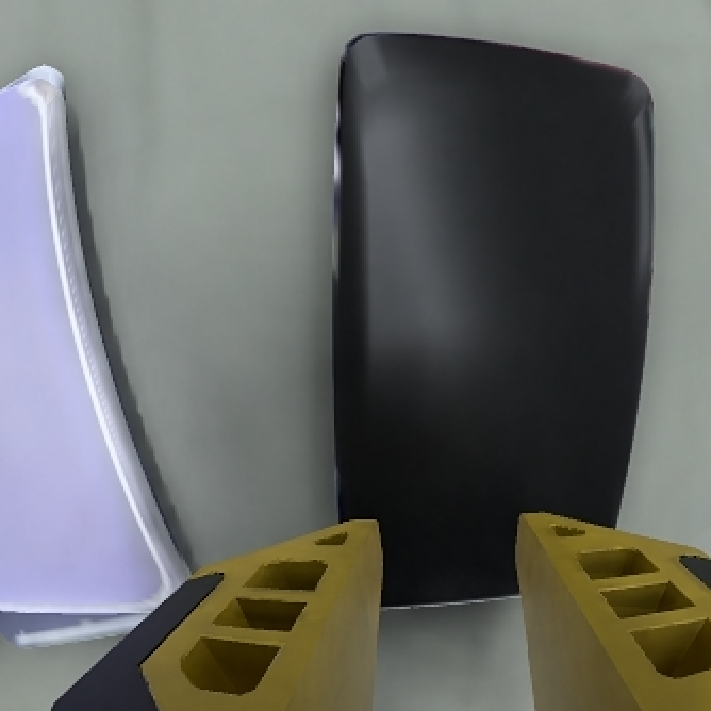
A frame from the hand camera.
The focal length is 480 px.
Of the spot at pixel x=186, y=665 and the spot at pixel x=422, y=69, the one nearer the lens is the spot at pixel x=186, y=665.
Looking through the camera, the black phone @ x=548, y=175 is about 11.4 centimetres away.
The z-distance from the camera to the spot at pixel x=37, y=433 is 10.8 centimetres.
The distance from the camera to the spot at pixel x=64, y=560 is 11.3 centimetres.
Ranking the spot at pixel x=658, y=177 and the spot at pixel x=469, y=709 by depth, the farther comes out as the spot at pixel x=469, y=709.
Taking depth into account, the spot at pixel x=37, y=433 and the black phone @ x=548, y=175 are 15.2 centimetres apart.
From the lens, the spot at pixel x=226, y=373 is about 12.8 centimetres away.
